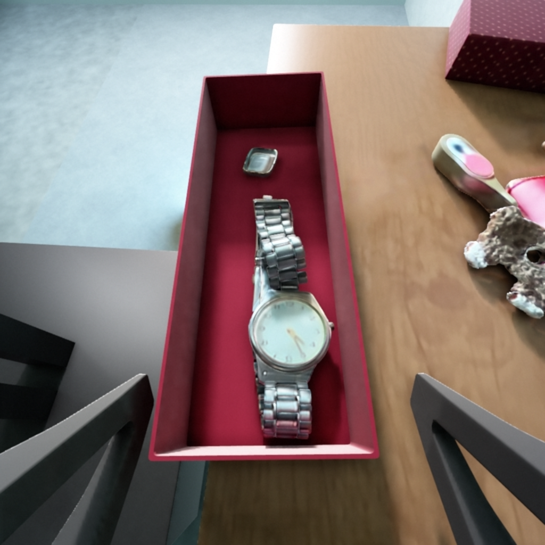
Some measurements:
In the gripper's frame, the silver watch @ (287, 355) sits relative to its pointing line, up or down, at 0.3 cm up.
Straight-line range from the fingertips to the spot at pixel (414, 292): 7.8 cm.
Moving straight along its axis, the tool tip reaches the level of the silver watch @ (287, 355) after 1.3 cm.
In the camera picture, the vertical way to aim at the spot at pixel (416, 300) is up.
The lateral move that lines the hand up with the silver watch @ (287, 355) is 0.3 cm to the right.
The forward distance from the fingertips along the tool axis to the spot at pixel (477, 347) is 2.5 cm.
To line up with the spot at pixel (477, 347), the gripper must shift right.
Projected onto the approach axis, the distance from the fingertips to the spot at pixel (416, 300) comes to 4.2 cm.
